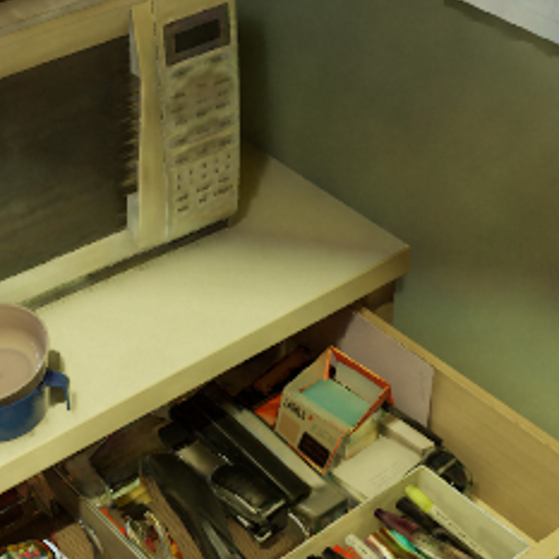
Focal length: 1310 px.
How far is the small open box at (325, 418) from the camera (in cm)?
142.0
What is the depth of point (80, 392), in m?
1.262
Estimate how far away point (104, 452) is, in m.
1.433
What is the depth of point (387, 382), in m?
1.443
